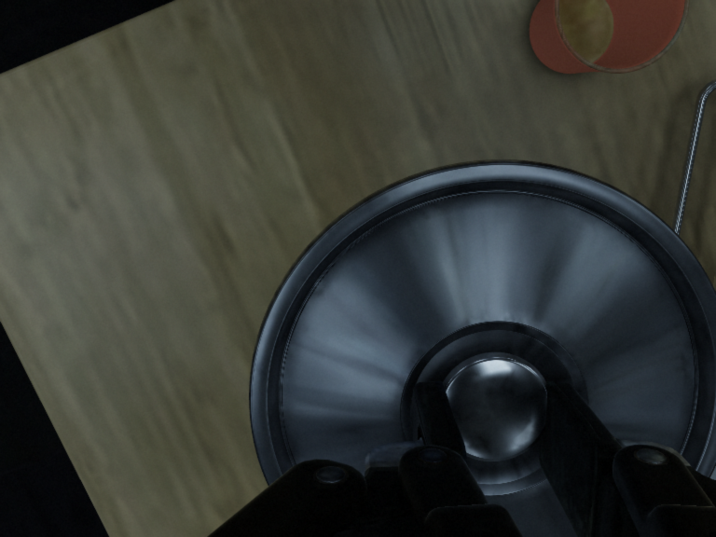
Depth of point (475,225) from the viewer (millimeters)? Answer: 161
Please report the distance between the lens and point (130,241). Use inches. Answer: 10.9
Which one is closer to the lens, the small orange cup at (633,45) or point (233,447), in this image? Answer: small orange cup at (633,45)
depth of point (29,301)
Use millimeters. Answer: 280
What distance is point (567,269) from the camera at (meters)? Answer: 0.162
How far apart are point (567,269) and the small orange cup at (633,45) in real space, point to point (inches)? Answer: 4.6
